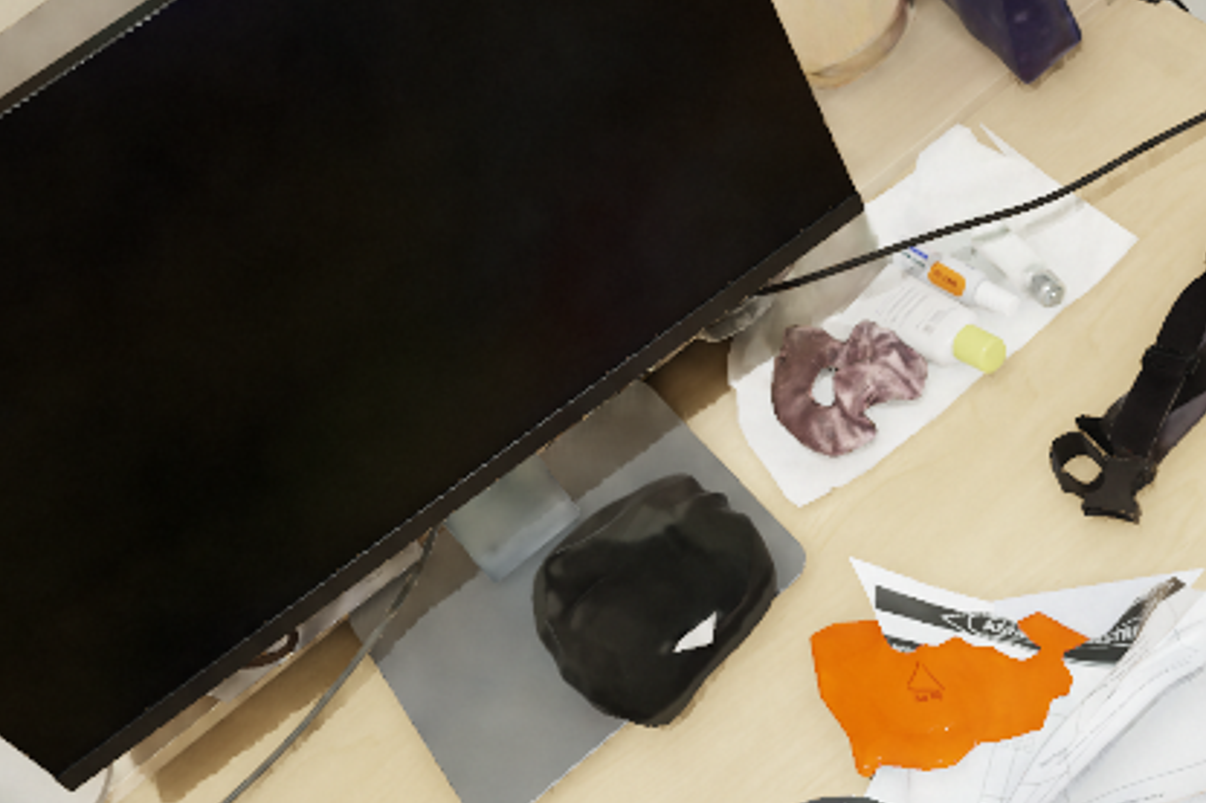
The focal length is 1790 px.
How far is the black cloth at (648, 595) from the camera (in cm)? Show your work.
Actual size ≈ 14.0 cm
Edge pixels: (568, 686), (730, 504)
Apparent size = √((730 - 568)² + (686 - 504)²) = 244 px
Depth = focal length × actual size / apparent size = 1790 × 14.0 / 244 = 102.7 cm
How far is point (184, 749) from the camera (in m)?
1.150
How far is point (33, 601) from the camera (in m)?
0.876
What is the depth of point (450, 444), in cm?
95.7
